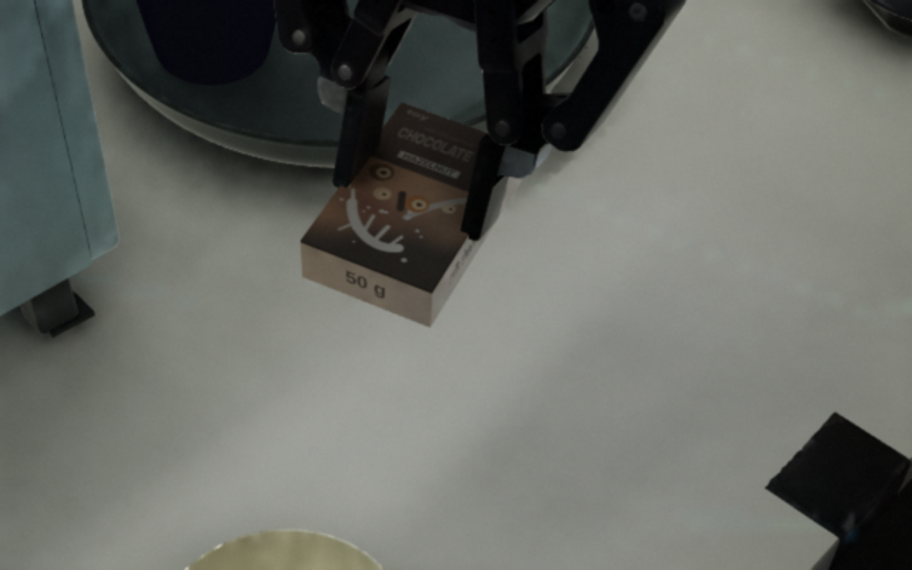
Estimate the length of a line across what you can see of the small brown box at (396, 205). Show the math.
Real size ≈ 4.9 cm
Endpoints: (353, 179), (474, 254)
Apparent size = √((474 - 353)² + (254 - 179)²) = 142 px
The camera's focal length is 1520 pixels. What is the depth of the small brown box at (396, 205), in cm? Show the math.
Distance from the camera = focal length × real size / apparent size = 1520 × 4.9 / 142 = 52.5 cm
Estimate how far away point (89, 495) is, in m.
0.575
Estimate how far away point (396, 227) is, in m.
0.509
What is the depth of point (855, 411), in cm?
61.5
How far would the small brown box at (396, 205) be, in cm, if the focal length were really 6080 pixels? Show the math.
Distance from the camera = focal length × real size / apparent size = 6080 × 4.9 / 142 = 209.8 cm
